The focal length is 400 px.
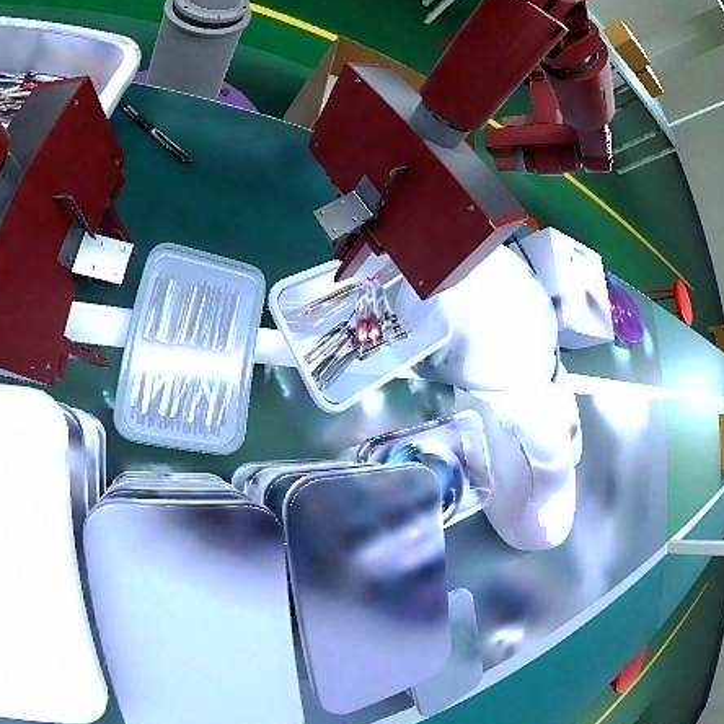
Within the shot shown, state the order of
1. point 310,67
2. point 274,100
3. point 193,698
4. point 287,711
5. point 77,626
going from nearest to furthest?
point 77,626 → point 193,698 → point 287,711 → point 274,100 → point 310,67

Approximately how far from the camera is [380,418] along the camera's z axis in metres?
0.503

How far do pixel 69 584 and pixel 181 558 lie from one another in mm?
64

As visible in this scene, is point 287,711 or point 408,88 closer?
point 287,711

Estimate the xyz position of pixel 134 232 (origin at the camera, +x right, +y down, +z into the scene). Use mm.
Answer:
(-254, -138, 381)

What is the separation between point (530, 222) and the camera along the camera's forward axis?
129.0 cm

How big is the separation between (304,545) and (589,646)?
0.917 metres

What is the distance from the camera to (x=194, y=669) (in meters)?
0.167

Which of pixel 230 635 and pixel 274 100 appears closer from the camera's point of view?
pixel 230 635

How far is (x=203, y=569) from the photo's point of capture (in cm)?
18.5

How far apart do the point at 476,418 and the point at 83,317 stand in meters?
0.457

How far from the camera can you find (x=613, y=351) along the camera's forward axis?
87.5cm

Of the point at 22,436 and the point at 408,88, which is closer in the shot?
the point at 22,436

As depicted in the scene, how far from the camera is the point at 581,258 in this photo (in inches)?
25.70

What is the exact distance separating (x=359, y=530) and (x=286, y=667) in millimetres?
102

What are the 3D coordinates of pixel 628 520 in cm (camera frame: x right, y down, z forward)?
(67.1, 41.9, 81.7)

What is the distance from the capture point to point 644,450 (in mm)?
912

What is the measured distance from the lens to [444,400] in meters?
0.560

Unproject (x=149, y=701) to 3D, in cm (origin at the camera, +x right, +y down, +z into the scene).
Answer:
(-12.8, 18.7, 14.8)

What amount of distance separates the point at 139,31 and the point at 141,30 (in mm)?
13

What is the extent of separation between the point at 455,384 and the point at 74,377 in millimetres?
446

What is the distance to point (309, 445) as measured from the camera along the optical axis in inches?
17.71

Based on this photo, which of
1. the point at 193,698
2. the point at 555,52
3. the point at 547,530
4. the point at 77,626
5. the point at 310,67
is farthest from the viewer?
the point at 310,67
